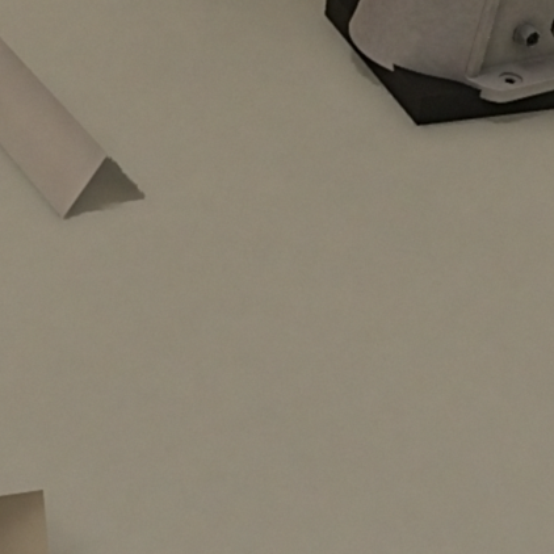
Distance of the spot at (16, 499) from camera < 5.6 ft? Reply YES or NO.

YES

The white tent name card located at (61, 170): less than 1.8 ft from camera? Reply YES or NO.

NO

how far away is the spot at (416, 78) from the camera in this shot

Roughly 4.1 ft

How far away does the spot at (462, 5) sit from the point where this was shot?

Roughly 4.0 ft

